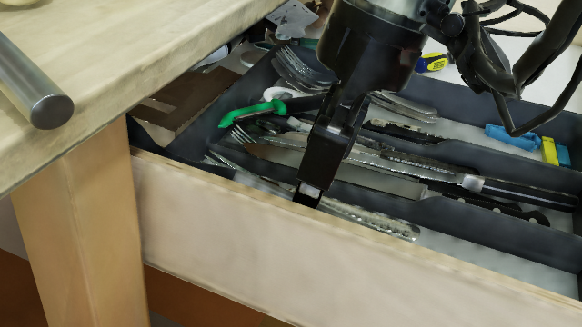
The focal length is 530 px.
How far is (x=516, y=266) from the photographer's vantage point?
477mm

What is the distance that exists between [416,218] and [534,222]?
10.9cm

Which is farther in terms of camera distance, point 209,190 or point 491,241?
point 491,241

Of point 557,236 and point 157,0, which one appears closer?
point 157,0

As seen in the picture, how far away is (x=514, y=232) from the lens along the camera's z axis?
0.483m

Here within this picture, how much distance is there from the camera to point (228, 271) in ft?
1.436

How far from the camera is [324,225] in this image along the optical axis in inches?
14.56

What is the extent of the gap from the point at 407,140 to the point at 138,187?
330 mm

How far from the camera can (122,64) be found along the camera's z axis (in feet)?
1.065

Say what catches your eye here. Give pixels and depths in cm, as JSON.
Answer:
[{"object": "knife", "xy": [566, 199], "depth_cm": 53.2}]

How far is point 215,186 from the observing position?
15.44 inches

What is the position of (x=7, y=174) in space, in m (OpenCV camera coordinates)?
(-0.136, 0.005, 0.256)

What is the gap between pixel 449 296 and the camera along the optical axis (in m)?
0.358

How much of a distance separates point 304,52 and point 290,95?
75 millimetres

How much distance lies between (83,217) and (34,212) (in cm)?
4.0

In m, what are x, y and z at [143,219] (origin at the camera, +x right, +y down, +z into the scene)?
(-0.124, 0.047, 0.447)

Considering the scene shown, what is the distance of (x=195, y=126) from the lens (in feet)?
1.793

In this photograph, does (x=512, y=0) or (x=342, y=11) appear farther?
(x=512, y=0)
